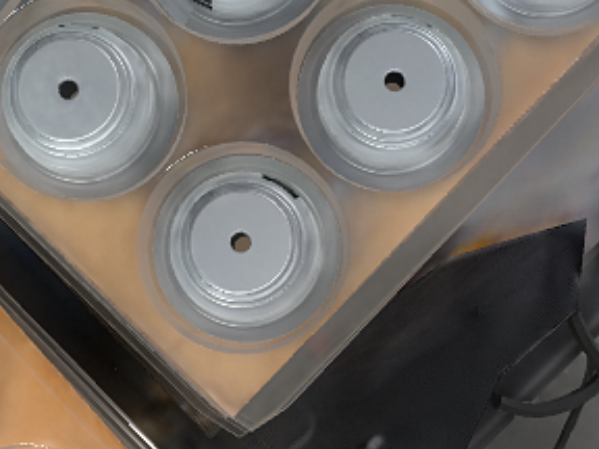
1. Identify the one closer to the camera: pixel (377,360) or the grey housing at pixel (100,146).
grey housing at pixel (100,146)
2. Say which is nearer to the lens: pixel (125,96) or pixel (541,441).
pixel (125,96)
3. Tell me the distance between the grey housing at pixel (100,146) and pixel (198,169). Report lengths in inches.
3.0
